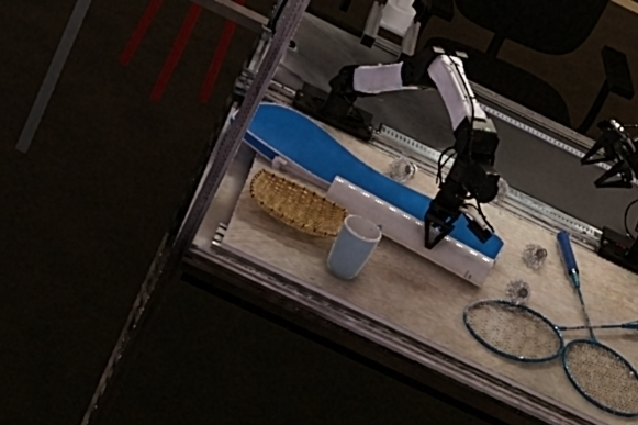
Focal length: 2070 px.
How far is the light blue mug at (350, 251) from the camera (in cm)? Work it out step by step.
Physical size ≈ 13.1 cm
Edges: (338, 276), (367, 219)
Apparent size = √((367 - 338)² + (276 - 219)²) = 64 px
Distance = focal length × physical size / apparent size = 2070 × 13.1 / 64 = 423.7 cm
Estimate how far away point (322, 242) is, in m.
4.350
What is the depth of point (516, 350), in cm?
434.0
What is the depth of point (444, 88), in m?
4.451
